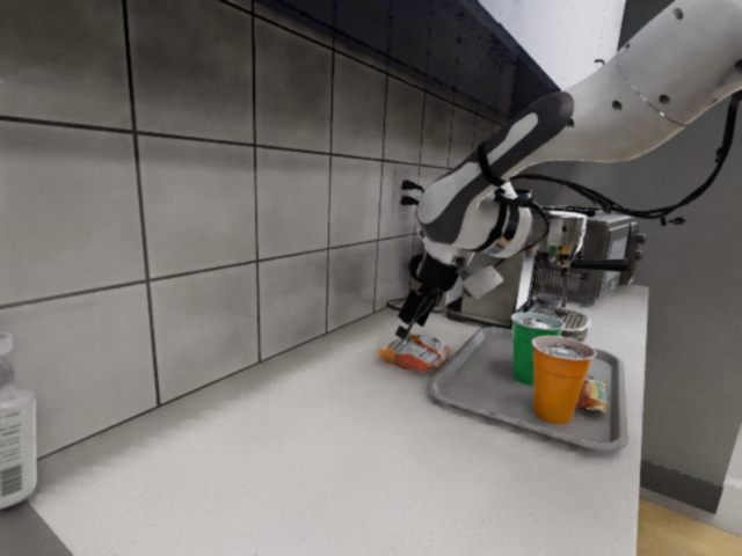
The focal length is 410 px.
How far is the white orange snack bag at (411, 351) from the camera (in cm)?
83.3
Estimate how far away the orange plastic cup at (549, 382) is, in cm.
66.9
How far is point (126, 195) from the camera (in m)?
0.549
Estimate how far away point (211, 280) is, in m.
0.681
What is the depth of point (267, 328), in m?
0.806
